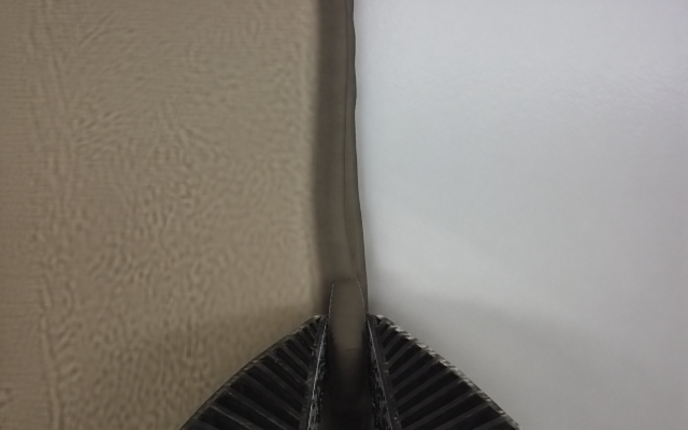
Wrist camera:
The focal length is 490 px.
<question>Where along the depth axis is point x=155, y=271, counting from the camera?</question>
<answer>The range from the camera to point x=155, y=271 is 14.4 centimeters.</answer>
<question>Estimate depth: point x=687, y=187.</question>
<answer>Point x=687, y=187 sits 15.7 centimeters from the camera.</answer>
<question>depth of point x=544, y=285</question>
<answer>The distance between the lens and point x=544, y=285 is 14.8 centimeters.</answer>
<question>Please tell me the depth of point x=290, y=276 as seen from the camera.</question>
<answer>From the lens, point x=290, y=276 is about 14.3 centimeters away.</answer>
<question>Depth to point x=208, y=154, please.</question>
<answer>The camera is separated from point x=208, y=154 by 15.3 centimeters.</answer>
<question>Between point x=306, y=9 and point x=290, y=276, what's the distance?</question>
<answer>From point x=306, y=9 to point x=290, y=276 it is 9.3 centimeters.</answer>
<question>Compute the depth of point x=306, y=9 in camera coordinates.</question>
<answer>From the lens, point x=306, y=9 is about 16.8 centimeters away.</answer>
<question>Checking: how far is point x=258, y=97 from my camera right now?</question>
<answer>Point x=258, y=97 has a depth from the camera of 15.9 centimeters.</answer>
